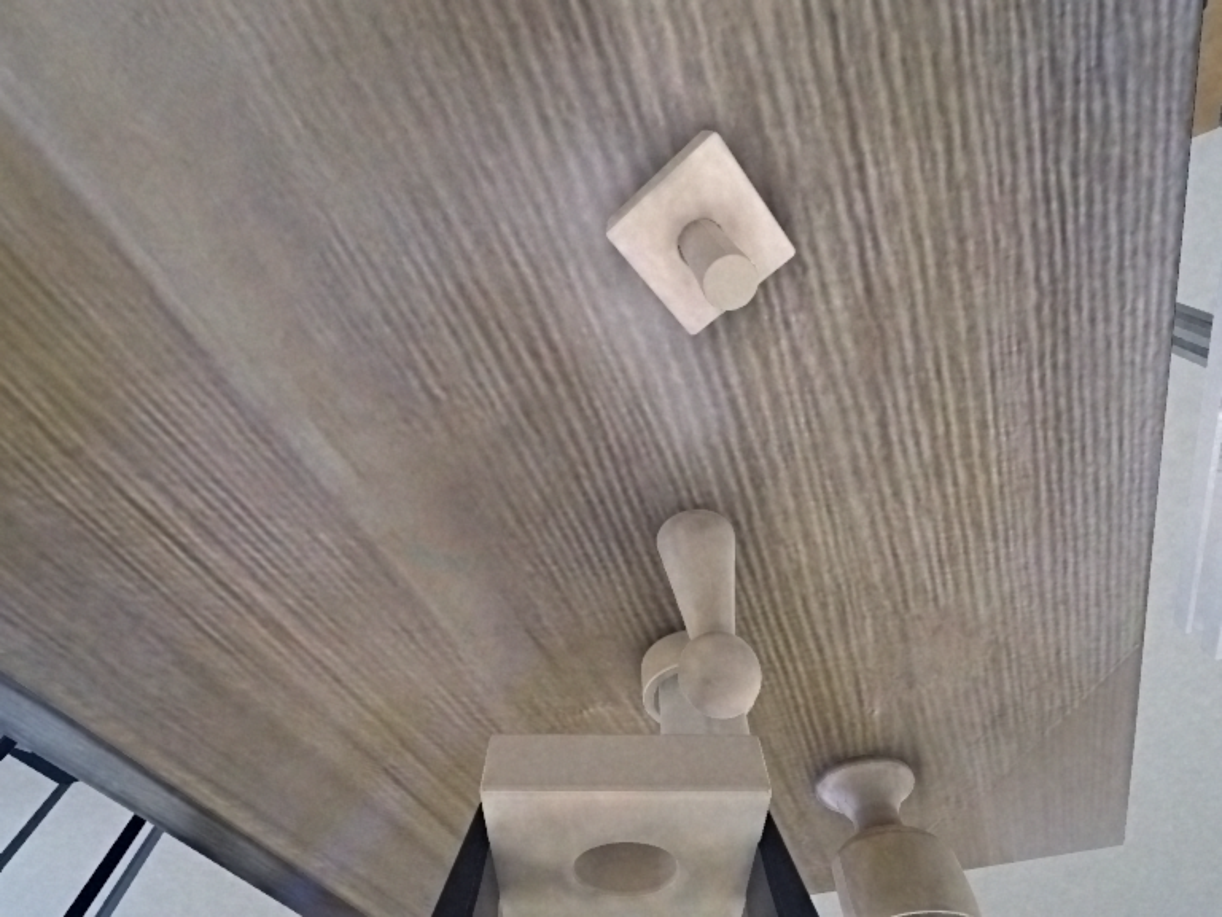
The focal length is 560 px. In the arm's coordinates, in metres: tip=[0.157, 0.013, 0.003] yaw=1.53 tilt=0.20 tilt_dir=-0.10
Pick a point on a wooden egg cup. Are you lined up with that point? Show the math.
Wooden egg cup: pixel (877, 865)
Going straight down, the gripper lands at: (623, 508)
Offset right in the picture ≈ 0.094 m
Offset up in the picture ≈ -0.130 m
Picture right, in the arm's axes = (cos(yaw), sin(yaw)) = (cos(1.53), sin(1.53)) = (0.041, 0.999)
Picture up, in the arm's axes = (-sin(yaw), cos(yaw)) = (-0.999, 0.041)
Move = offset right * picture right + offset up * picture up = 0.094 * (0.041, 0.999) + (-0.130) * (-0.999, 0.041) = (0.134, 0.089) m
New position = tip + move = (0.157, 0.013) + (0.134, 0.089) = (0.291, 0.102) m
Length of the move = sqrt(0.134^2 + 0.089^2) = 0.161 m
Lined up (within 0.02 m)? 0.161 >= 0.02, so no
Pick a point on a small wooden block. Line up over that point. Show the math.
Small wooden block: pixel (705, 164)
Going straight down, the gripper lands at: (623, 508)
Offset right in the picture ≈ 0.014 m
Offset up in the picture ≈ 0.096 m
Picture right, in the arm's axes = (cos(yaw), sin(yaw)) = (cos(1.53), sin(1.53)) = (0.041, 0.999)
Picture up, in the arm's axes = (-sin(yaw), cos(yaw)) = (-0.999, 0.041)
Move = offset right * picture right + offset up * picture up = 0.014 * (0.041, 0.999) + 0.096 * (-0.999, 0.041) = (-0.095, 0.018) m
New position = tip + move = (0.157, 0.013) + (-0.095, 0.018) = (0.062, 0.031) m
Length of the move = sqrt((-0.095)^2 + 0.018^2) = 0.097 m
Lined up before the move (within 0.02 m)? 0.097 >= 0.02, so no
